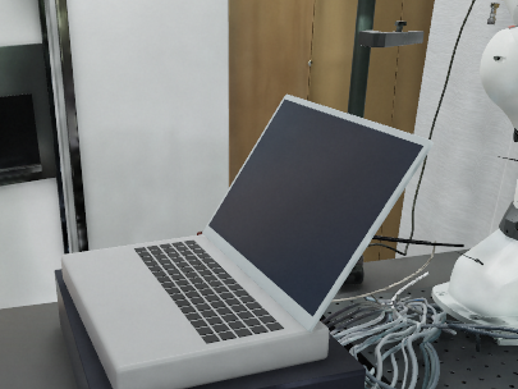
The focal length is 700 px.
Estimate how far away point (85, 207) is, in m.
2.004
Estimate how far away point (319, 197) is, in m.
0.844
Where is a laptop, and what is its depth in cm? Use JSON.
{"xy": [328, 177], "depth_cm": 84.6}
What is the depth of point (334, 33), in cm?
231.7
